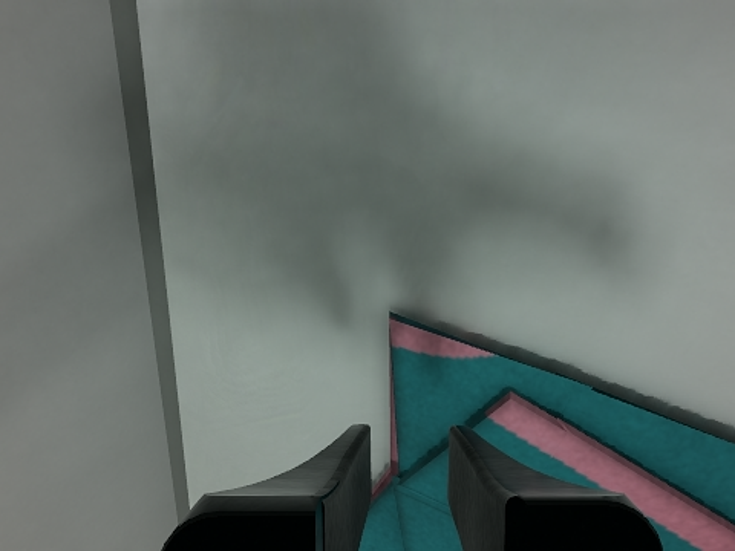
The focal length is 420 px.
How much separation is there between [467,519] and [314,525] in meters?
0.06

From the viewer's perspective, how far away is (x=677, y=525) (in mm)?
138

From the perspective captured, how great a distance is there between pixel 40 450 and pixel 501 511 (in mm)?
210

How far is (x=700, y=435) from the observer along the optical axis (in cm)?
12.8

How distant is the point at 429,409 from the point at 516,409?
0.117 ft

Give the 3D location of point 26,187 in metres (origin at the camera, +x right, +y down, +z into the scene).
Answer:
(-0.116, -0.030, 0.156)

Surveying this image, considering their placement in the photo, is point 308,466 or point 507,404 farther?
point 507,404

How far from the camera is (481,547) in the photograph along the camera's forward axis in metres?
0.08

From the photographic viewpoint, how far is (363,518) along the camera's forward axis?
116 mm

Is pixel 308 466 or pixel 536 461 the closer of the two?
pixel 308 466

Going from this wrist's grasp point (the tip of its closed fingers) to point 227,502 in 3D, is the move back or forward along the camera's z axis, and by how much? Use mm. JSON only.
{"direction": "back", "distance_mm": 67}

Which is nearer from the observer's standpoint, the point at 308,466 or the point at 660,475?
the point at 308,466

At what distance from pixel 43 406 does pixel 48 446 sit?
2.2 cm

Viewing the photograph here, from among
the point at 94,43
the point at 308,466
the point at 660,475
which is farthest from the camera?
the point at 94,43

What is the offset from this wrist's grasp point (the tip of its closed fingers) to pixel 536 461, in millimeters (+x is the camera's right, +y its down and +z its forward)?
(50, 12, 19)

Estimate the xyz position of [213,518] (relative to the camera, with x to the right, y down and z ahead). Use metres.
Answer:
(-0.022, 0.035, 0.062)

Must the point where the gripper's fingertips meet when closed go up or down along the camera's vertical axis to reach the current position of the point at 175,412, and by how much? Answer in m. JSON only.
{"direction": "down", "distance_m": 0.028}

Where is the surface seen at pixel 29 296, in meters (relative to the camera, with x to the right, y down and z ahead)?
(-0.125, 0.008, 0.169)

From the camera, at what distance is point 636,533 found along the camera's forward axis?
0.06 metres

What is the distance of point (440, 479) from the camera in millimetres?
174

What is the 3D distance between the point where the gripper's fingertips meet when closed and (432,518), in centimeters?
7.7

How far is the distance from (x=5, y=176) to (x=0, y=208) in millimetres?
11

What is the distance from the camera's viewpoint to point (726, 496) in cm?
13.1

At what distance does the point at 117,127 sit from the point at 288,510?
0.17 metres

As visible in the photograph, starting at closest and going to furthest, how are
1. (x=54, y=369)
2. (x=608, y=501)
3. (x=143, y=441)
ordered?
(x=608, y=501) → (x=54, y=369) → (x=143, y=441)

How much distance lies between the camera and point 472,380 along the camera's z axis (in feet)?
0.50

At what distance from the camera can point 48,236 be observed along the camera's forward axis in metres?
0.17
